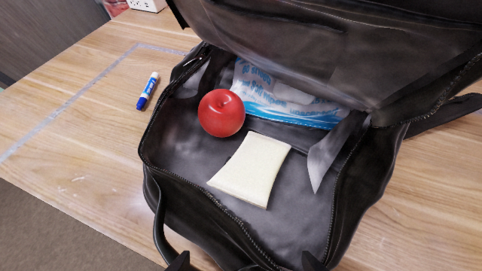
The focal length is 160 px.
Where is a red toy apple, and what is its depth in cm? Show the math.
Pixel: (223, 111)
Opposite edges: (221, 88), (221, 137)
Apparent span = 137 - 88 = 49 px
True span ~ 7.6 cm
Distance = focal length * true span / apparent span = 160 * 7.6 / 49 = 24.8 cm
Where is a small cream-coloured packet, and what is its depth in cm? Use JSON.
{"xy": [260, 152], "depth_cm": 23.3}
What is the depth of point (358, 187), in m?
0.194
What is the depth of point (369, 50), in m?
0.105
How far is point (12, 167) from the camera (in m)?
0.327
